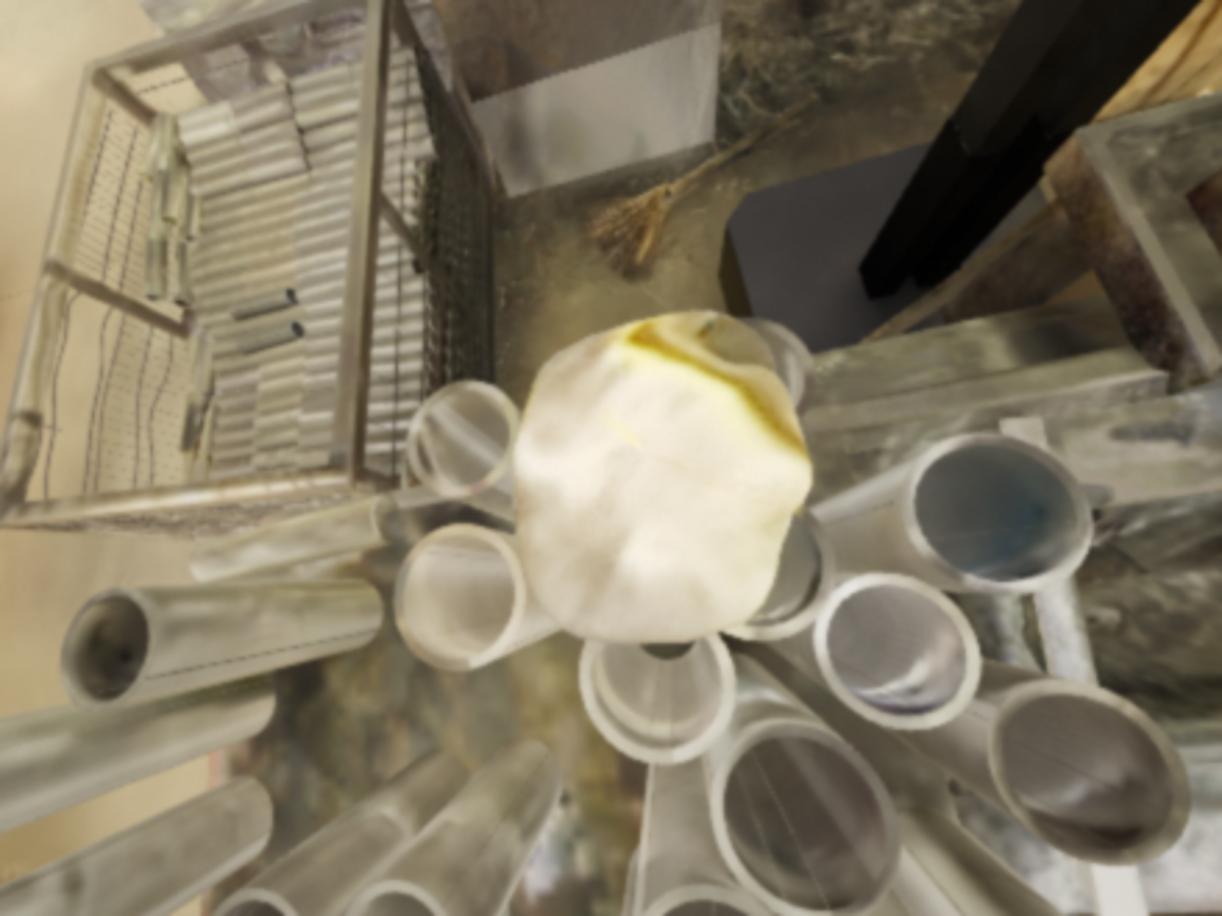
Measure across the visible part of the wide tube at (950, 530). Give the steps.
Physical size: about 4.8 cm
Edges: (950, 440), (950, 590)
Apparent size = 590 - 440 = 150 px
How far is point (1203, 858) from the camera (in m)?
0.26
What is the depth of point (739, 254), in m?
1.07
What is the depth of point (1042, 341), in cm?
39.0
